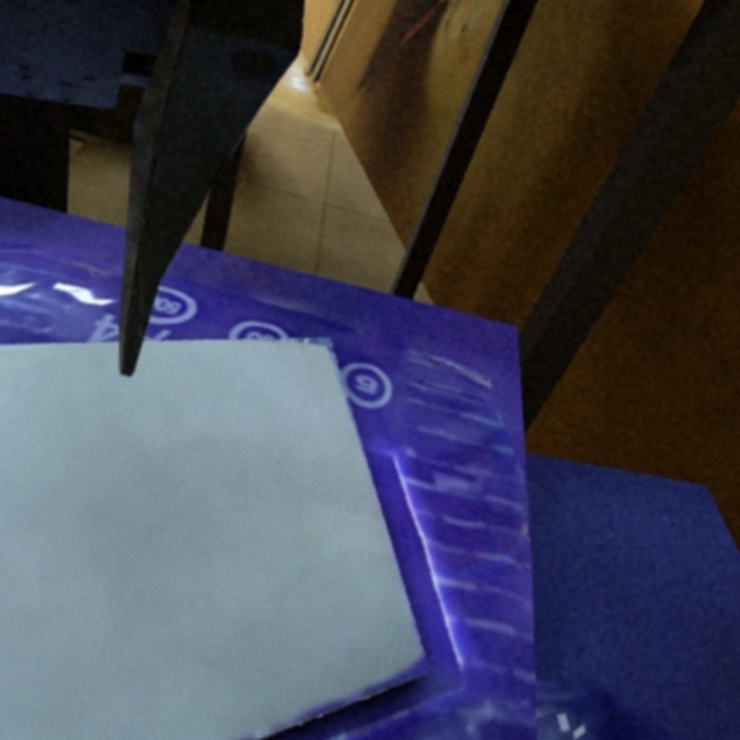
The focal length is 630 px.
viewer distance to the pale grey paper sheet at (x=170, y=533) (cm):
28.8
range to the point at (x=282, y=269) (cm):
48.1
lens-to-point at (x=394, y=101) distance (cm):
155.0
the point at (x=196, y=15) distance from viewpoint (cm):
10.1
line length the pale grey paper sheet at (x=170, y=533) to the point at (x=196, y=15) (cm):
23.6
the point at (x=43, y=173) observed depth (cm):
45.2
the point at (x=711, y=192) range from camera (cm):
69.1
